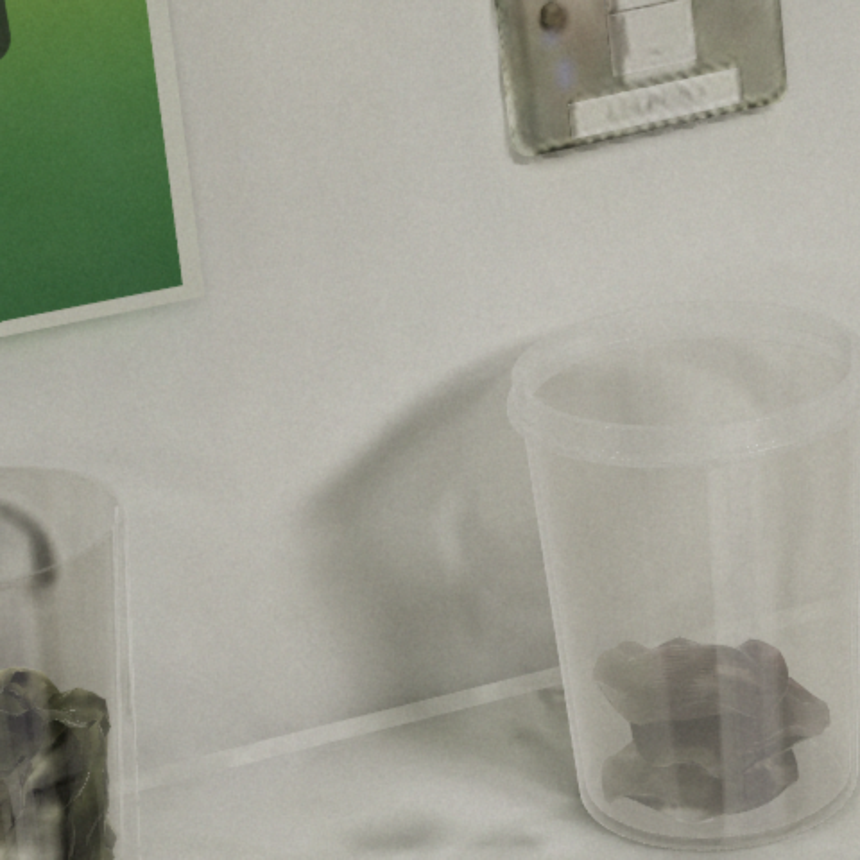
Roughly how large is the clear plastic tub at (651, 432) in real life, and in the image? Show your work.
Actual span ≈ 15.5 cm
Edge pixels: (691, 301), (691, 848)
Span in pixels = 848 - 301 = 547 px
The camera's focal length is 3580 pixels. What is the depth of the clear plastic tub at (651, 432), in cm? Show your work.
Distance = focal length · actual span / span in pixels = 3580 · 15.5 / 547 = 101.4 cm
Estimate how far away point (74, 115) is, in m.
0.97
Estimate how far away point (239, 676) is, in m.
1.05
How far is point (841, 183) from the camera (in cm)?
107.9
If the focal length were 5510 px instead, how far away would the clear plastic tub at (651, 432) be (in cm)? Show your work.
Distance = focal length · actual span / span in pixels = 5510 · 15.5 / 547 = 156.1 cm
